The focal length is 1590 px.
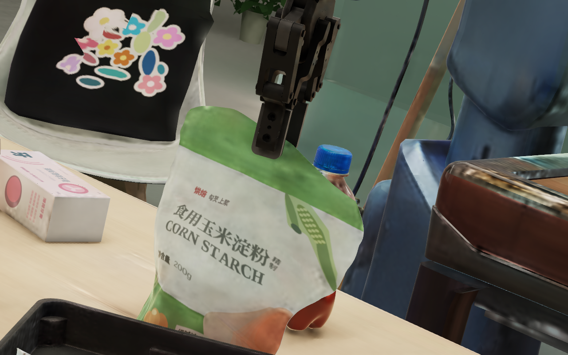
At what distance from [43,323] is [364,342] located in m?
0.317

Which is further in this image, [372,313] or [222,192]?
[372,313]

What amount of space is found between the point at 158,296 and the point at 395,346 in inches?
10.17

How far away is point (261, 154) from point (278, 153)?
13 mm

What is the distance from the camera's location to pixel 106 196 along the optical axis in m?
1.449

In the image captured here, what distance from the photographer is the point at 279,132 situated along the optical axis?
3.765ft

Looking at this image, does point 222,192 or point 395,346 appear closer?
point 222,192

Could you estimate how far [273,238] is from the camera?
117.3cm

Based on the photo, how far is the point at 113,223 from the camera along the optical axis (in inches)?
60.19

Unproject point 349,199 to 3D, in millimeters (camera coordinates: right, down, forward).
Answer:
(48, 17, 1174)

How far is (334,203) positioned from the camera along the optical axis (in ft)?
3.860

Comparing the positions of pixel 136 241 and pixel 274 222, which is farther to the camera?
pixel 136 241

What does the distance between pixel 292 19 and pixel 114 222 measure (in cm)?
48.0

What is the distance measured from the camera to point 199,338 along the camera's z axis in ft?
3.830

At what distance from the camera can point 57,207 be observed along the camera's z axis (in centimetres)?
141.8

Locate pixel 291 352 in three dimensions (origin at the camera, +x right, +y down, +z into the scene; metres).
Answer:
(0.006, 0.142, 1.294)

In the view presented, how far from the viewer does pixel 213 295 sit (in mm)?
1182

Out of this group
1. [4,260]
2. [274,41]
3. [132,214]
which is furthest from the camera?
[132,214]

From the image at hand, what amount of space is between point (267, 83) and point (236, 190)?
0.322ft

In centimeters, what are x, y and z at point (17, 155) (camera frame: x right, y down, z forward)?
(-25.3, -2.1, 151.3)

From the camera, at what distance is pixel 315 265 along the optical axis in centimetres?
117.7

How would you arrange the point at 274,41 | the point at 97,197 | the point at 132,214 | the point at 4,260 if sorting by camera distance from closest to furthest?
the point at 274,41
the point at 4,260
the point at 97,197
the point at 132,214

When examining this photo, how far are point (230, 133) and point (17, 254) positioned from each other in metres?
0.285
